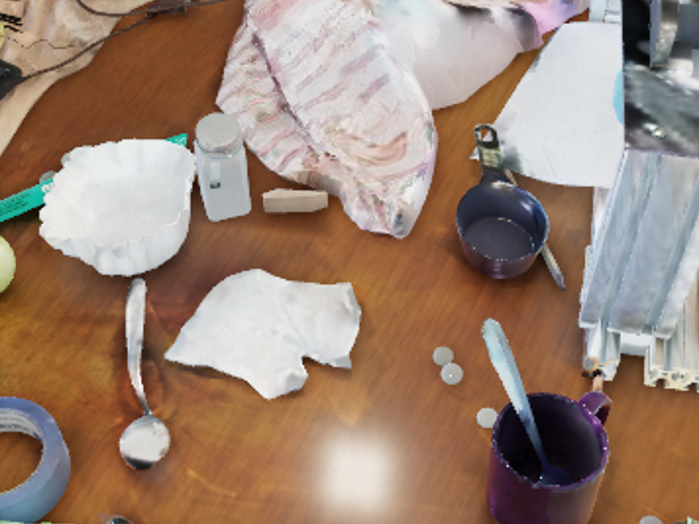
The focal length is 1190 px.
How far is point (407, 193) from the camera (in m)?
1.154
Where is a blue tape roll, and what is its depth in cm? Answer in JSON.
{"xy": [46, 487], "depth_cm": 97.0}
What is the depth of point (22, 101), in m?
1.284
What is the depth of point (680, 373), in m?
1.005
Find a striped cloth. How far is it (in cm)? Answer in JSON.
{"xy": [338, 44], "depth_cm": 121.5}
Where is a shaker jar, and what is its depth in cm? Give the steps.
Location: (222, 175)
Opposite edges: (198, 181), (247, 175)
Apparent span = sqrt((247 - 198)^2 + (181 - 175)^2) = 49 px
Actual span ≈ 4.6 cm
Distance from the camera = focal length * actual span / apparent span = 1190 * 4.6 / 49 = 111.7 cm
